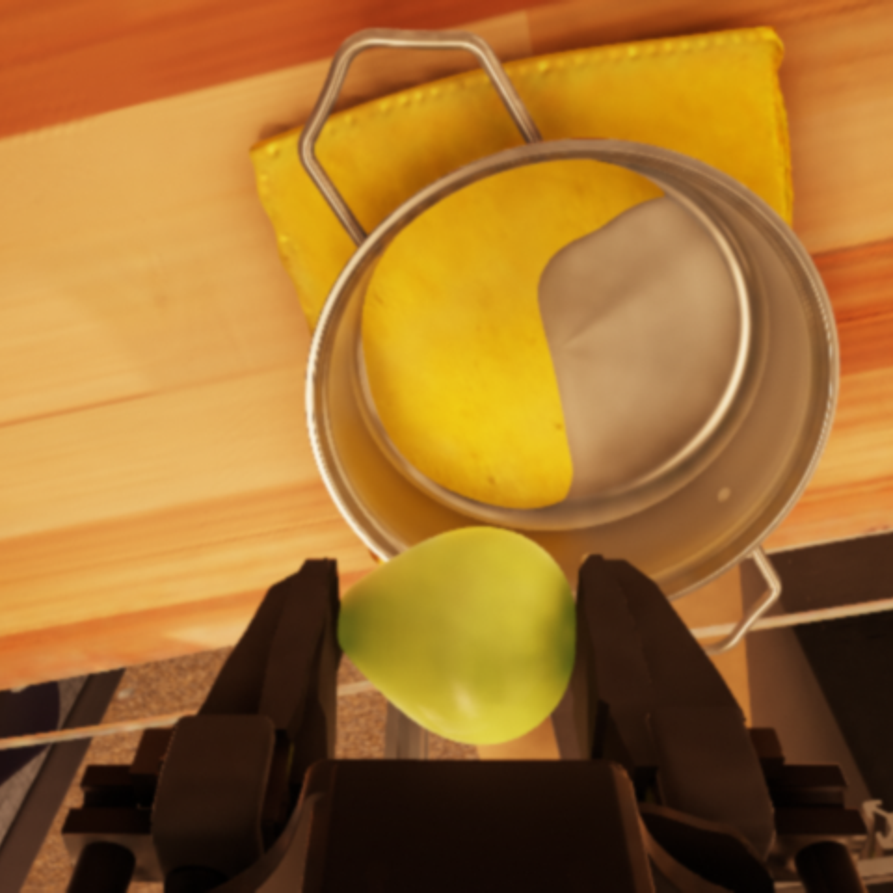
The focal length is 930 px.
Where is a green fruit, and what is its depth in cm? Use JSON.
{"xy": [447, 665], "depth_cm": 13.5}
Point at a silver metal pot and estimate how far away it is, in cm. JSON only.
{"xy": [681, 445], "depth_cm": 21.1}
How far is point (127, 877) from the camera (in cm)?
11.2
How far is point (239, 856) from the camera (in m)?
0.11
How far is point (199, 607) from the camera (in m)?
0.24
